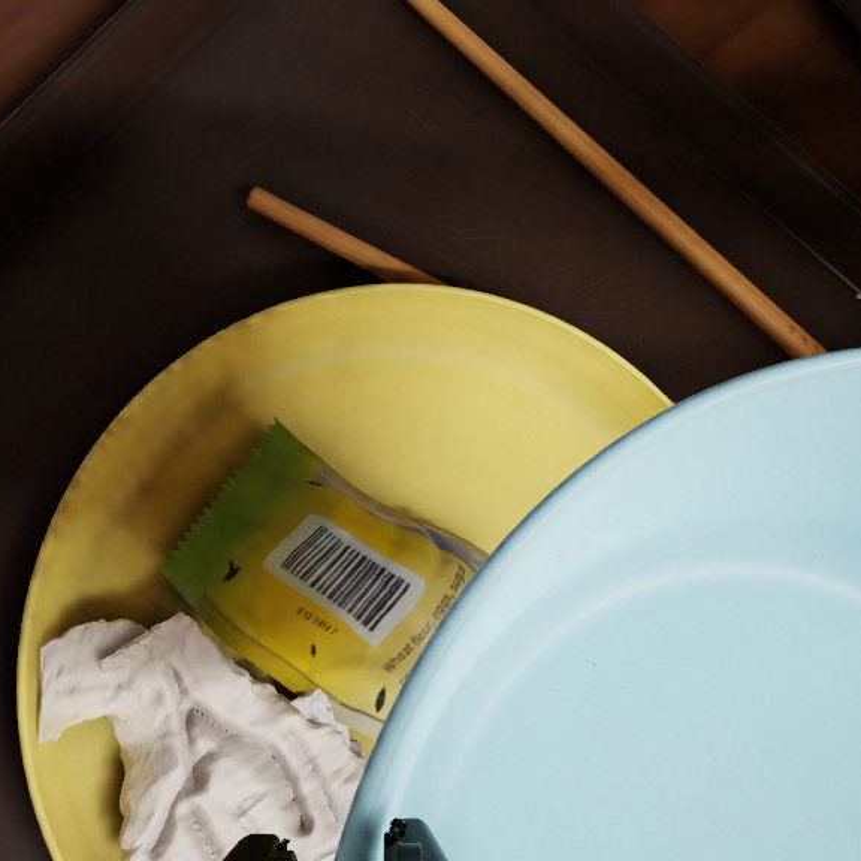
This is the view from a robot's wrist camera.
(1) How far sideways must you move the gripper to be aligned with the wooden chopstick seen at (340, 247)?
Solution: Left 1.1 cm
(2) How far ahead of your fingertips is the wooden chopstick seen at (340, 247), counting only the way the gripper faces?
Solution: 20.9 cm
